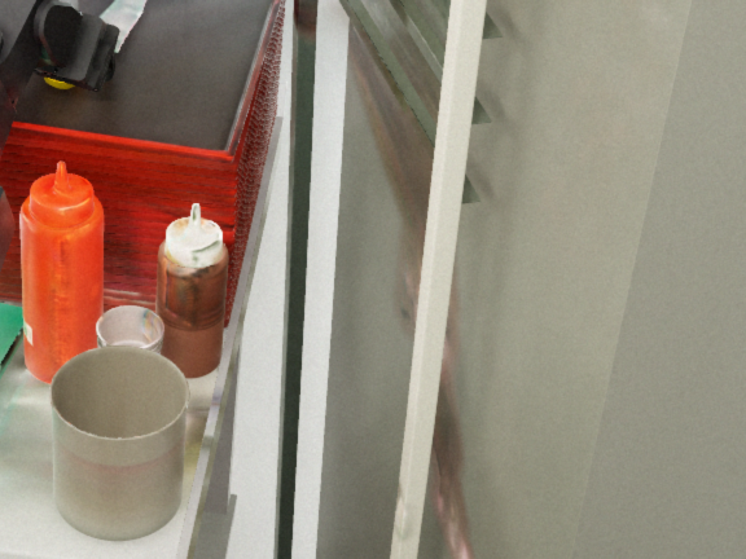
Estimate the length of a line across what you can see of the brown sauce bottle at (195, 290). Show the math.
Real size ≈ 6.8 cm
Edges: (156, 288), (226, 293)
Apparent size = √((226 − 156)² + (293 − 288)²) = 70 px
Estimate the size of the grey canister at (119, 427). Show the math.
Real size ≈ 17.4 cm
Edges: (119, 345), (119, 540)
Apparent size = 540 − 345 = 195 px
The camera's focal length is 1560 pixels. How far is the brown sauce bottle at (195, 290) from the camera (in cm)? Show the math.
Distance = focal length × real size / apparent size = 1560 × 6.8 / 70 = 151.5 cm
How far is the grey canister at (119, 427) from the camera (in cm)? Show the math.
Distance = focal length × real size / apparent size = 1560 × 17.4 / 195 = 139.2 cm
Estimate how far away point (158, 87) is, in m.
1.60
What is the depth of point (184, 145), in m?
1.49
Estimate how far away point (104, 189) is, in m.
1.53
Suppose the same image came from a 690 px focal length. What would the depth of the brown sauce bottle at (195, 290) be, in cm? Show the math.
Distance = focal length × real size / apparent size = 690 × 6.8 / 70 = 67.0 cm
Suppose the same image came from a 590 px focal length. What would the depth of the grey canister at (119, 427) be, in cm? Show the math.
Distance = focal length × real size / apparent size = 590 × 17.4 / 195 = 52.6 cm
